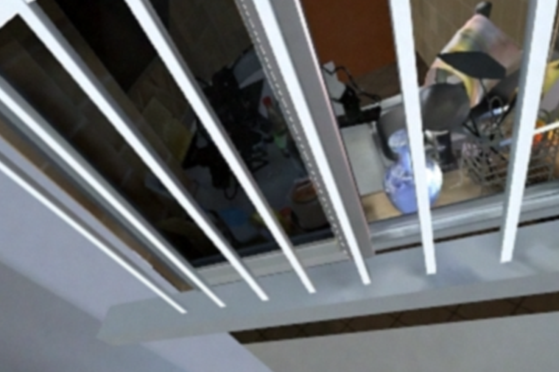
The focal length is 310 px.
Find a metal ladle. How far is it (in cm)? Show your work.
Location: (452, 103)
Opposite edges: (450, 130), (459, 87)
Size in the image = √((459 - 450)² + (130 - 87)²) = 44 px
Physical size ≈ 7.3 cm
Depth = focal length · physical size / size in the image = 310 · 7.3 / 44 = 51.4 cm
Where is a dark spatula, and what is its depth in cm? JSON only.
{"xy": [478, 69], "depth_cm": 54.4}
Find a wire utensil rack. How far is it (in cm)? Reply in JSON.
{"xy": [497, 142], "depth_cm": 60.8}
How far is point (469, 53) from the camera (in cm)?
51.2
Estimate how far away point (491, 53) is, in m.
0.747
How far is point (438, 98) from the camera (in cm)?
53.4
